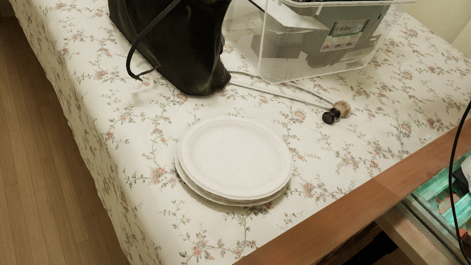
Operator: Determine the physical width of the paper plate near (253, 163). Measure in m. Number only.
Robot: 0.252
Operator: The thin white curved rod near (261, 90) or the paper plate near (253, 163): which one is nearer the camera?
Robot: paper plate
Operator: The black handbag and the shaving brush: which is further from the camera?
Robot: shaving brush
